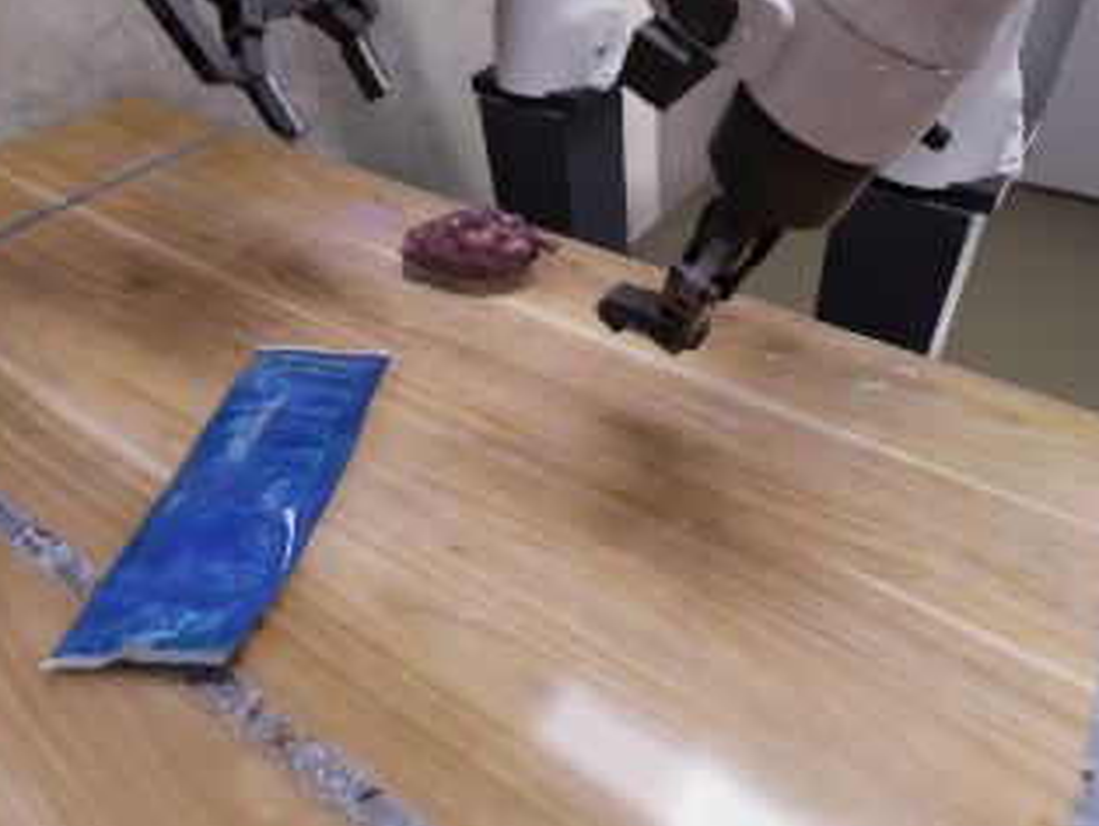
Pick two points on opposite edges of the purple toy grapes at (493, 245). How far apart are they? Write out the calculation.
Real span ~ 14.7 cm
Edge pixels: (402, 245), (560, 245)
Span in the image = 560 - 402 = 158 px
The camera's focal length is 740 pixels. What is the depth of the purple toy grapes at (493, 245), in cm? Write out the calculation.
Depth = focal length * real span / span in the image = 740 * 14.7 / 158 = 68.8 cm
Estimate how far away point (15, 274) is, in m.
0.713
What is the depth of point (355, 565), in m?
0.462
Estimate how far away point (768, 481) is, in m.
0.498
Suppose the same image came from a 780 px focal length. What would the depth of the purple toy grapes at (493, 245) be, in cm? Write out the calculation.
Depth = focal length * real span / span in the image = 780 * 14.7 / 158 = 72.6 cm
